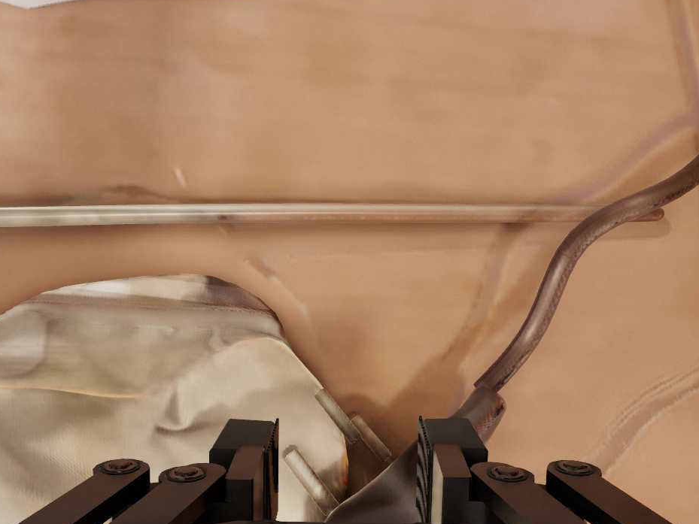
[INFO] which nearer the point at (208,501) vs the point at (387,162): point at (208,501)
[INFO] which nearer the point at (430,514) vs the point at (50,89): point at (430,514)
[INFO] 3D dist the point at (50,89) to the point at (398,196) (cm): 10.8
